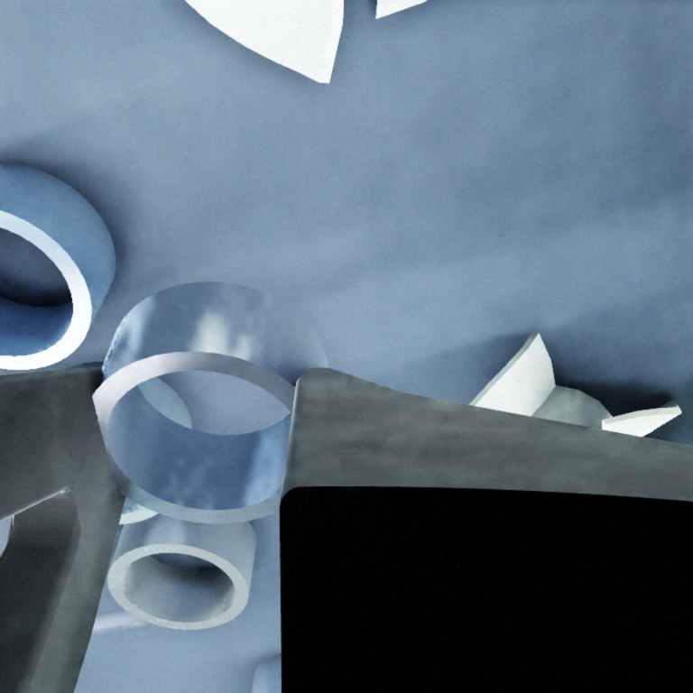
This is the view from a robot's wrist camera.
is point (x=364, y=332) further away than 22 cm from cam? No.
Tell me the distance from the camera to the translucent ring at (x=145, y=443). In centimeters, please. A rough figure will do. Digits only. 8
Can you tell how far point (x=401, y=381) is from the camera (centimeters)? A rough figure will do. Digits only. 11
